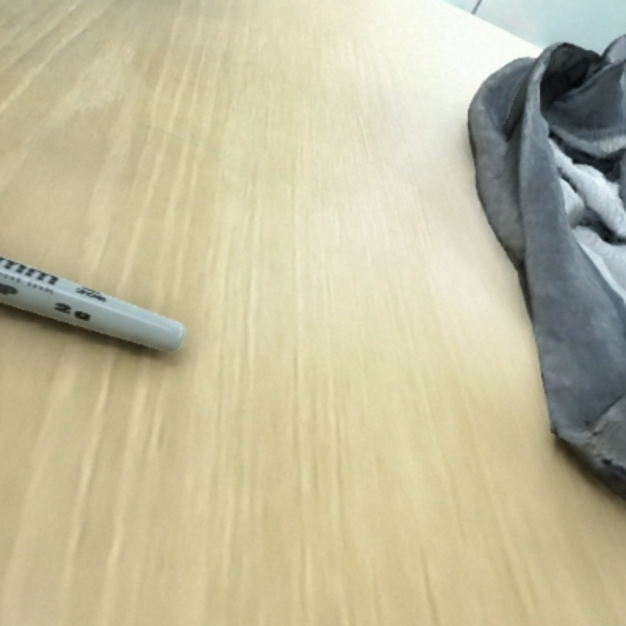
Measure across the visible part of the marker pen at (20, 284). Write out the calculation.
Real span ≈ 1.1 cm
Endpoints: (13, 306), (27, 266)
Span in pixels = √((27 - 13)² + (306 - 266)²) = 42 px
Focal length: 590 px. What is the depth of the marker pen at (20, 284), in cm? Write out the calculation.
Depth = focal length · real span / span in pixels = 590 · 1.1 / 42 = 15.5 cm
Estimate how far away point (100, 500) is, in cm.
13.0
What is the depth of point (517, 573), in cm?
16.1
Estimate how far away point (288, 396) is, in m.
0.172
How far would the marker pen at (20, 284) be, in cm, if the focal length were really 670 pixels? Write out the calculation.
Depth = focal length · real span / span in pixels = 670 · 1.1 / 42 = 17.5 cm
